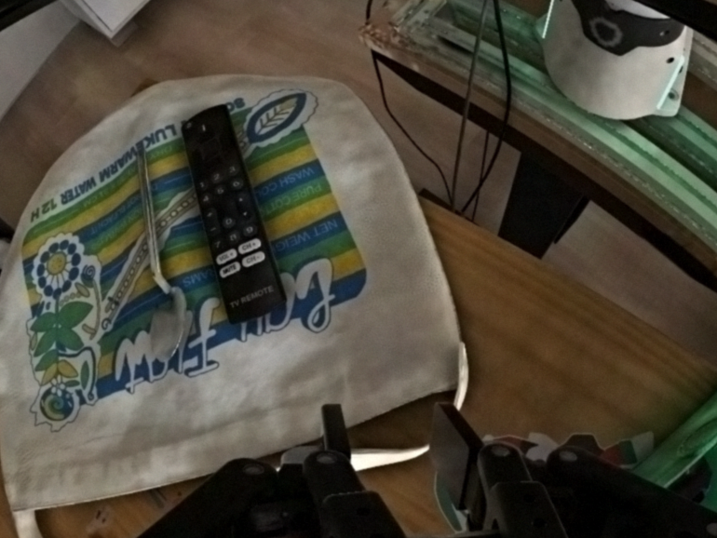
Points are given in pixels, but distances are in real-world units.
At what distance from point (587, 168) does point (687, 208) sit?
4.95 inches

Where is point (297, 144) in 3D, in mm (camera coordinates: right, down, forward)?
(-39, -81, 310)

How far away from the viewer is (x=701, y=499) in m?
0.19

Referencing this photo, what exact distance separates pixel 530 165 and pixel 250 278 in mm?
521

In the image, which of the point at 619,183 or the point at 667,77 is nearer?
the point at 667,77

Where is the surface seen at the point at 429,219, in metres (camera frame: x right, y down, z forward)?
(0.042, -0.029, 0.288)

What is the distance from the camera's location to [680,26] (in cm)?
33.2

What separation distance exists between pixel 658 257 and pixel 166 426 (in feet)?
4.20

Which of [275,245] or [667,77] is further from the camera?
[667,77]

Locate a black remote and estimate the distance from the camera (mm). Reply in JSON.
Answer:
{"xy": [221, 184], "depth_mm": 296}

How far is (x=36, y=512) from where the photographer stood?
283 millimetres

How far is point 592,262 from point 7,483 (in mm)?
1270

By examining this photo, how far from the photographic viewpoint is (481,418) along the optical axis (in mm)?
253

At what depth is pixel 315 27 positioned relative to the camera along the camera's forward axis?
60.84 inches

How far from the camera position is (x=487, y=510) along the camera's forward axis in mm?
103

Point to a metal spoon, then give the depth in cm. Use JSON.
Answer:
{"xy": [172, 318], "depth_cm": 28.4}

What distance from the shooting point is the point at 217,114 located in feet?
1.03

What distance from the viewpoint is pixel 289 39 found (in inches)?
61.05

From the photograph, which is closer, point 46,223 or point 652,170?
point 46,223
